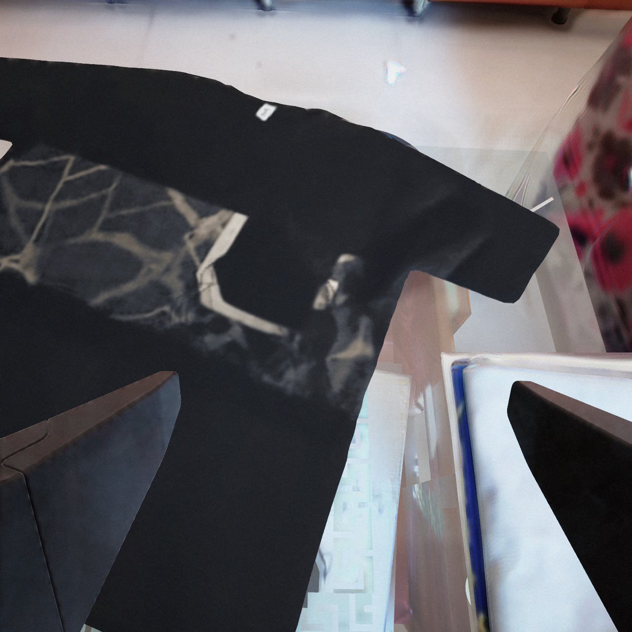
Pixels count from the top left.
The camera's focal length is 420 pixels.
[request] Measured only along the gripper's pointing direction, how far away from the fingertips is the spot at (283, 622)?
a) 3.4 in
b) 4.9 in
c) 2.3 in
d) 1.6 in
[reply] b
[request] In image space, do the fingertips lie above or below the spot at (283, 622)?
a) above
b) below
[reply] a
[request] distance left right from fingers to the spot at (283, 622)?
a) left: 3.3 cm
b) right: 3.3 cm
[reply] a
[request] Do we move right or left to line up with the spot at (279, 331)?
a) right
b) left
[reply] b
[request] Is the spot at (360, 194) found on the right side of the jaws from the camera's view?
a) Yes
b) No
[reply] a
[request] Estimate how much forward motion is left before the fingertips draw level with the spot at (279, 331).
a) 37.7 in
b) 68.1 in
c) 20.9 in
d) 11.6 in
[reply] d
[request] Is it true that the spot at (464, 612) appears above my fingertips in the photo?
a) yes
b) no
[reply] b
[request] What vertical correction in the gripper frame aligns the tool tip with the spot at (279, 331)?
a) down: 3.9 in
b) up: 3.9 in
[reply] a
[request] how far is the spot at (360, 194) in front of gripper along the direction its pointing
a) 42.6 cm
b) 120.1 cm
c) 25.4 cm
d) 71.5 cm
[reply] a
